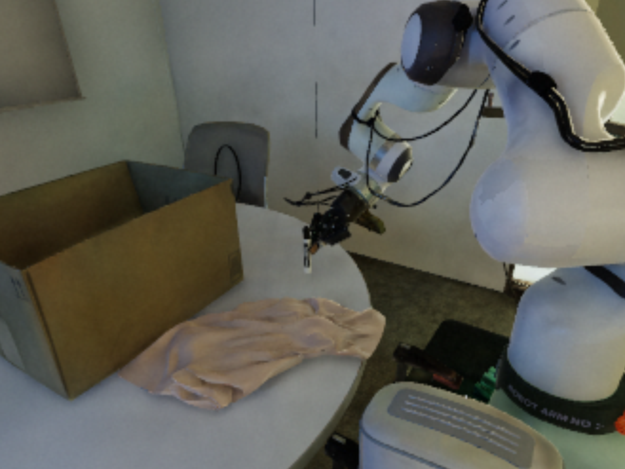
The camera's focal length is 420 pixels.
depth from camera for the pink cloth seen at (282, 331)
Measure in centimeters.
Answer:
Approximately 84.5 cm
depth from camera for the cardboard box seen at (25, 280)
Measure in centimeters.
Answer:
Approximately 59.9 cm
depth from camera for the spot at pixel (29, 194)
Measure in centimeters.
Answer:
Approximately 90.8 cm
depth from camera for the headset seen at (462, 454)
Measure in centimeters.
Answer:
Approximately 32.9 cm
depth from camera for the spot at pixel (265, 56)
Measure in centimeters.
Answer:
Approximately 256.7 cm
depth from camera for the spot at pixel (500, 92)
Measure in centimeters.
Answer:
Approximately 47.9 cm
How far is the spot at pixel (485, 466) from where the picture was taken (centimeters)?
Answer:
Approximately 32.1 cm
